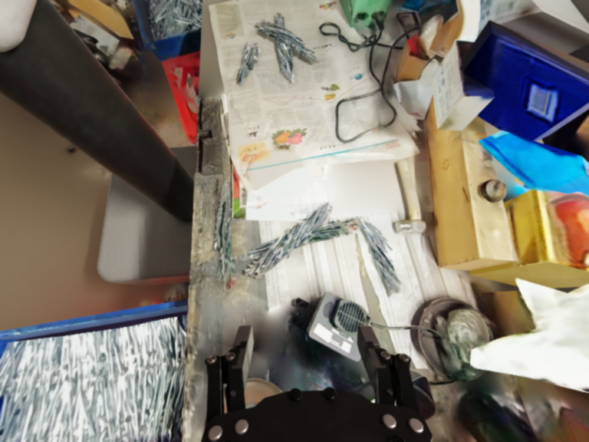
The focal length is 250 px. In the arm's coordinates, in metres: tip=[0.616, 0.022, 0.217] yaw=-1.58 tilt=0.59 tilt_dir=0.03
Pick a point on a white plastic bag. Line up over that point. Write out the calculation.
White plastic bag: pixel (552, 316)
Going straight down, the gripper lands at: (299, 316)
Gap right in the picture ~ 0.315 m
Gap up in the picture ~ 0.004 m
Picture right, in the arm's axes = (cos(yaw), sin(yaw)) = (cos(-1.58), sin(-1.58)) = (-0.009, -1.000)
Picture up, in the arm's axes = (-sin(yaw), cos(yaw)) = (1.000, -0.009)
Move = gap right * picture right + gap up * picture up = 0.315 * (-0.009, -1.000) + 0.004 * (1.000, -0.009) = (0.001, -0.315) m
Goal = tip + move = (0.616, 0.022) + (0.001, -0.315) = (0.617, -0.293) m
Length of the move = sqrt(0.001**2 + (-0.315)**2) = 0.315 m
Lined up already (within 0.02 m)? 0.315 >= 0.02, so no
